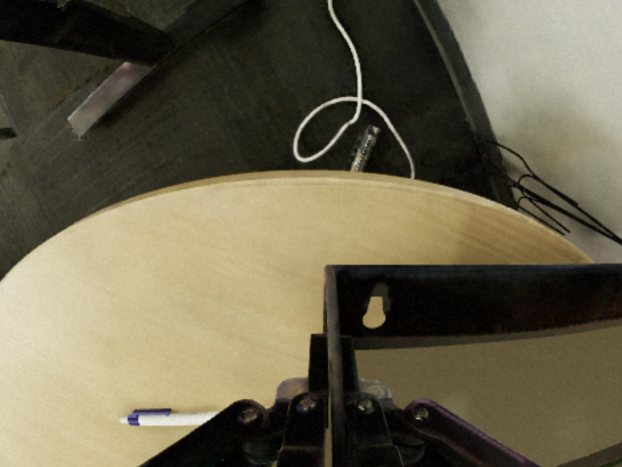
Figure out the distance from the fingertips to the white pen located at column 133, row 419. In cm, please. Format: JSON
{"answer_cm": 20.7}
